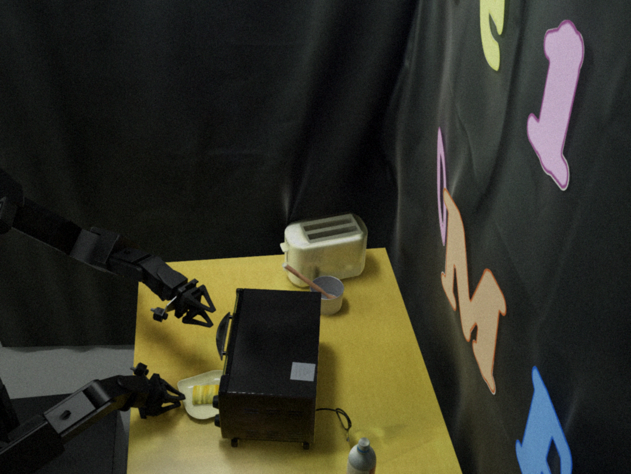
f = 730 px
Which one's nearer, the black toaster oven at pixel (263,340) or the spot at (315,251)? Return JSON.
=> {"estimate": "black toaster oven at pixel (263,340)"}
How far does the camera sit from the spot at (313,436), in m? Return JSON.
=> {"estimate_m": 1.77}
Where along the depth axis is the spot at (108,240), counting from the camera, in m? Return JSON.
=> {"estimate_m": 2.04}
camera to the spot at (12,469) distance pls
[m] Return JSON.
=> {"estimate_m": 1.55}
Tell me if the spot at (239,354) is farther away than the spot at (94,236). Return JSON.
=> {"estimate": false}
